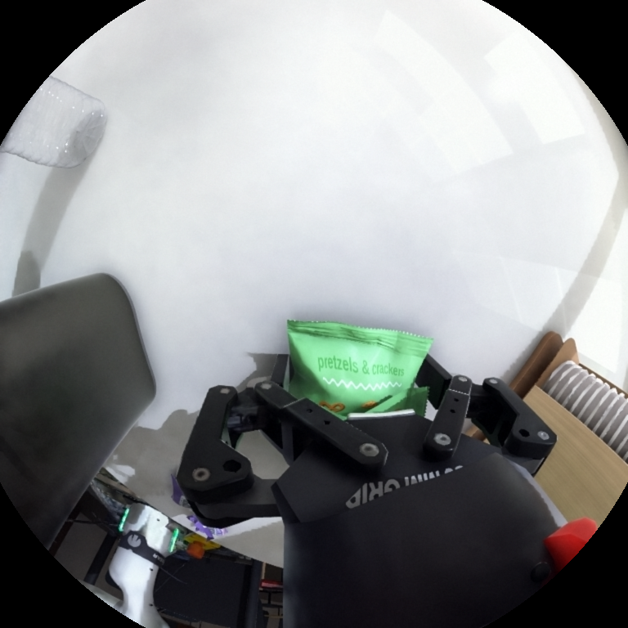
<question>Find the distance between the spot at pixel (x=53, y=339) and the camera. I need it in cm.</question>
<answer>Maybe 7.1 centimeters.</answer>
<question>Find the distance between the spot at pixel (x=80, y=216) and the camera. I need it in cm.</question>
<answer>Maybe 12.2 centimeters.</answer>
<question>Find the distance between the spot at pixel (x=501, y=352) and the camera. I need it in cm.</question>
<answer>Maybe 16.6 centimeters.</answer>
<question>Find the distance between the spot at pixel (x=363, y=330) and the camera. I need it in cm.</question>
<answer>Maybe 12.9 centimeters.</answer>
<question>Find the distance between the spot at pixel (x=362, y=325) and the camera. I need it in cm.</question>
<answer>Maybe 15.4 centimeters.</answer>
<question>Find the distance between the spot at pixel (x=345, y=167) and the camera. I need it in cm.</question>
<answer>Maybe 12.6 centimeters.</answer>
<question>The spot at pixel (x=205, y=444) is less than 12 centimeters from camera, true?</question>
<answer>yes</answer>
